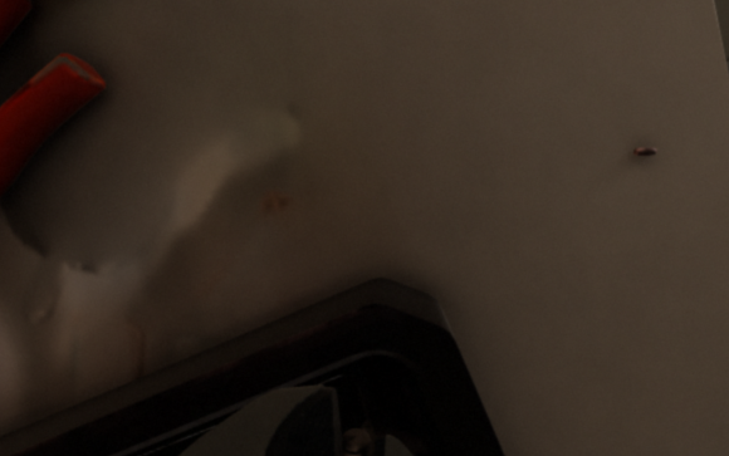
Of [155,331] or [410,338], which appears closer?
[410,338]

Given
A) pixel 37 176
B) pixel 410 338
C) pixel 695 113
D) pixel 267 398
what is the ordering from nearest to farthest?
1. pixel 267 398
2. pixel 410 338
3. pixel 695 113
4. pixel 37 176

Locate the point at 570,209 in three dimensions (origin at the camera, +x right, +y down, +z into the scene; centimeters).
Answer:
(8.5, -0.7, 16.2)

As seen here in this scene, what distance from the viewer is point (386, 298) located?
136 mm

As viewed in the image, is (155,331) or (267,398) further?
(155,331)

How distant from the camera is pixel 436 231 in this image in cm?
16.7

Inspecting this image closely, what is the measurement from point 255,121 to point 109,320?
0.11 meters

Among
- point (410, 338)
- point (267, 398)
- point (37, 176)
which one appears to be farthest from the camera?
point (37, 176)

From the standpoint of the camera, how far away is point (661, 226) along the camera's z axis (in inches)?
6.29

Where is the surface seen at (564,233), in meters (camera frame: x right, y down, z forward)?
(0.083, 0.003, 0.163)

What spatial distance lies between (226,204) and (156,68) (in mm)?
59

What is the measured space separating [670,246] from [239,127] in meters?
0.18

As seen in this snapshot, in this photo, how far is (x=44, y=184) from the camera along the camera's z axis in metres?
0.18

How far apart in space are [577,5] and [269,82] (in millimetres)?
123

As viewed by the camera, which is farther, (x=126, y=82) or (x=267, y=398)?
(x=126, y=82)

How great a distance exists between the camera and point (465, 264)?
0.17 meters

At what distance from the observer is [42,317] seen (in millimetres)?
182

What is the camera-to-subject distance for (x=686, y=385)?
163 millimetres

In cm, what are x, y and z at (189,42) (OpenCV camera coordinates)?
(-6.8, -7.2, 16.9)

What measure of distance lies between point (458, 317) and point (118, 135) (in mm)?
158

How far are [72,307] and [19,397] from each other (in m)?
0.05

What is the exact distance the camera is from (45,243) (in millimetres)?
180

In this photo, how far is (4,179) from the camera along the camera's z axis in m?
0.17
